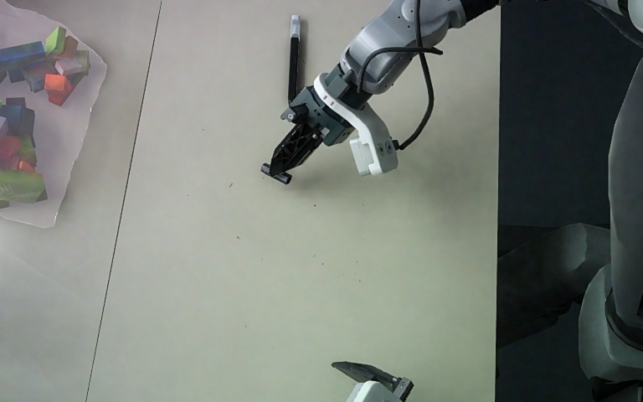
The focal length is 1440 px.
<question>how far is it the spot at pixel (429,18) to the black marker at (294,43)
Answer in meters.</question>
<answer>0.25 m</answer>
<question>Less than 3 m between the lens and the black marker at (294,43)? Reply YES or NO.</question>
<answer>YES</answer>
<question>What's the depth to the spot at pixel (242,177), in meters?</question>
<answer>1.55 m</answer>
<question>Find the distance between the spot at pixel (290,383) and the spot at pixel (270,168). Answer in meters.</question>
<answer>0.23 m</answer>
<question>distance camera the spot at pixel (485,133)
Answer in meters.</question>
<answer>1.61 m</answer>
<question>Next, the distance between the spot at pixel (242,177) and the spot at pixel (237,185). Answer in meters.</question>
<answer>0.01 m</answer>
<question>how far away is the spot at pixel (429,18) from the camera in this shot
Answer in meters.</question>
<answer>1.44 m</answer>
